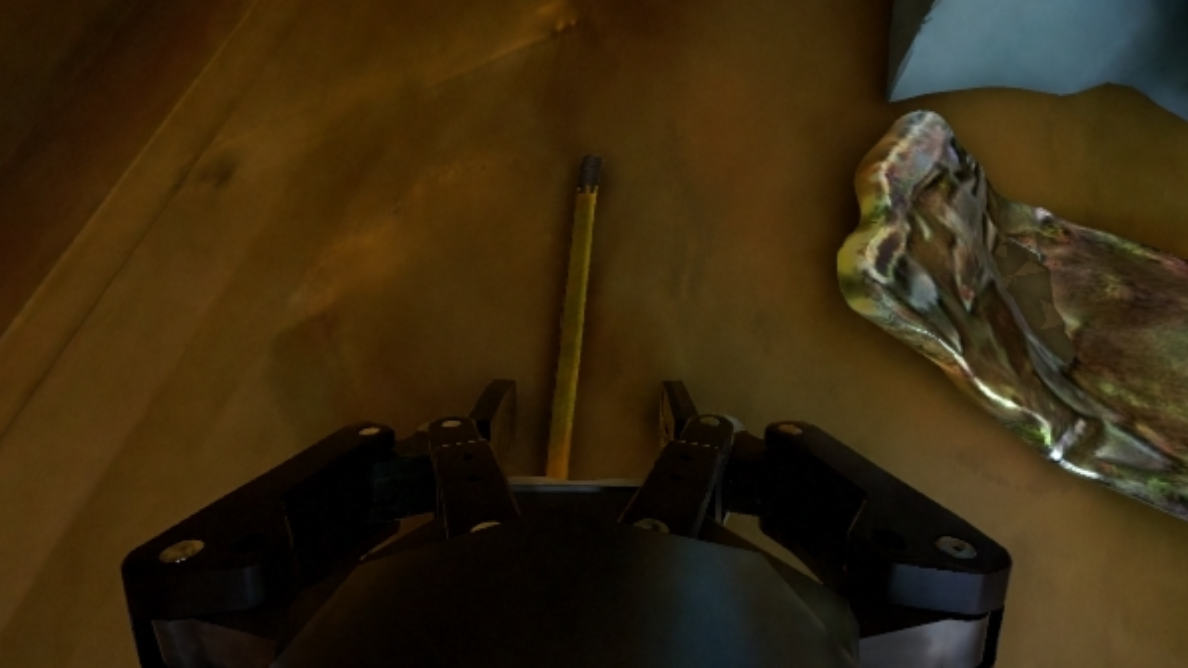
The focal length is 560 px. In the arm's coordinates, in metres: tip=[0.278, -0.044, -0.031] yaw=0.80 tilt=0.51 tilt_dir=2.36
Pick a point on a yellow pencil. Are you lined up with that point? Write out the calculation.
Yellow pencil: at (569, 328)
Spot straight below the gripper: (587, 404)
Gap right in the image ~ -0.007 m
Gap up in the image ~ 0.026 m
Image right, in the arm's axes = (cos(yaw), sin(yaw)) = (cos(0.80), sin(0.80)) = (0.697, 0.717)
Image up, in the arm's axes = (-sin(yaw), cos(yaw)) = (-0.717, 0.697)
Move = gap right * image right + gap up * image up = -0.007 * (0.697, 0.717) + 0.026 * (-0.717, 0.697) = (-0.024, 0.013) m
Goal = tip + move = (0.278, -0.044) + (-0.024, 0.013) = (0.254, -0.031) m
Length of the move = sqrt((-0.024)**2 + 0.013**2) = 0.027 m
Lined up (within 0.02 m)? 0.027 >= 0.02, so no
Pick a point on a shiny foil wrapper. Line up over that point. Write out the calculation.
Shiny foil wrapper: at (1091, 347)
Spot straight below the gripper: (587, 404)
Gap right in the image ~ 0.174 m
Gap up in the image ~ 0.020 m
Image right, in the arm's axes = (cos(yaw), sin(yaw)) = (cos(0.80), sin(0.80)) = (0.697, 0.717)
Image up, in the arm's axes = (-sin(yaw), cos(yaw)) = (-0.717, 0.697)
Move = gap right * image right + gap up * image up = 0.174 * (0.697, 0.717) + 0.020 * (-0.717, 0.697) = (0.107, 0.139) m
Goal = tip + move = (0.278, -0.044) + (0.107, 0.139) = (0.385, 0.095) m
Length of the move = sqrt(0.107**2 + 0.139**2) = 0.175 m
Lined up already (within 0.02 m)? 0.175 >= 0.02, so no
